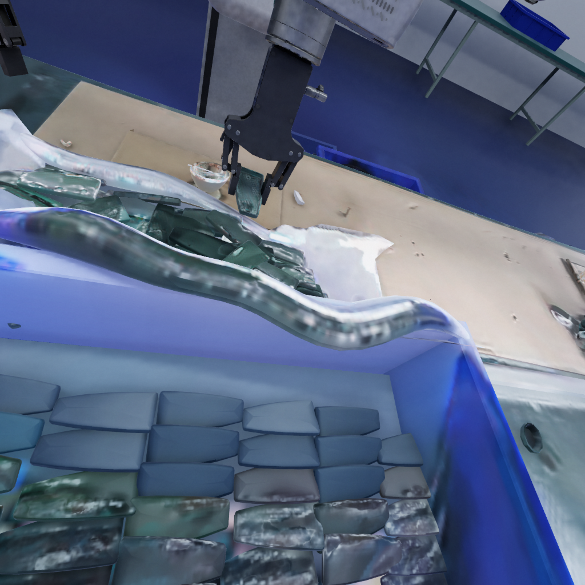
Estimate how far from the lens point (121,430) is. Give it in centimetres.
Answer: 27.2
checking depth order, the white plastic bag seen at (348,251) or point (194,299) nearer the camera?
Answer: point (194,299)
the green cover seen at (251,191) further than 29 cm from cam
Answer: yes
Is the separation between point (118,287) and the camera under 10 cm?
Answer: no
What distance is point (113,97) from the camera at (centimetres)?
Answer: 53.3
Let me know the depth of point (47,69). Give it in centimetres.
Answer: 51.9
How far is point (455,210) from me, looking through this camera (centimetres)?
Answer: 74.0
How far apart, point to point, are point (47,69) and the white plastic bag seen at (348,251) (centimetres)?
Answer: 57.2
